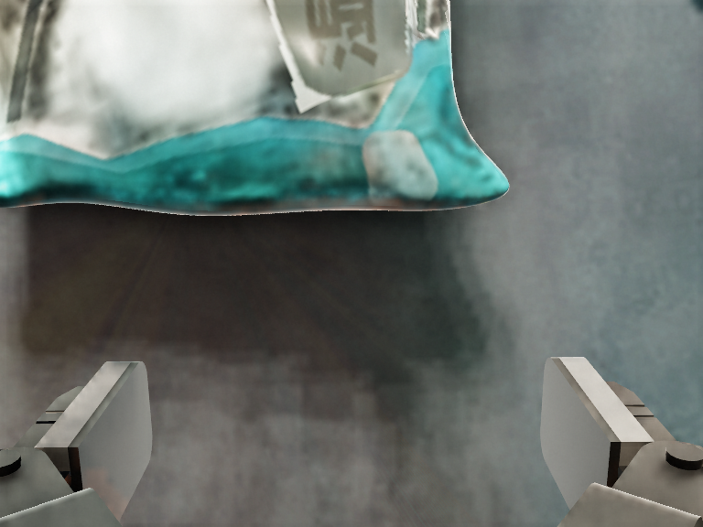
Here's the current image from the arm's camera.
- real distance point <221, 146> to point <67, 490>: 132 millimeters
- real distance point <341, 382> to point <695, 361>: 120 millimeters
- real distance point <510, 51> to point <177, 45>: 111 millimeters
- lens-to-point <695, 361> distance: 249 millimeters
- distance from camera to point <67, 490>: 97 millimeters
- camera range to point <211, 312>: 249 millimeters
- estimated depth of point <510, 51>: 250 millimeters
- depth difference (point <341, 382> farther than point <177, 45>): 37 millimeters
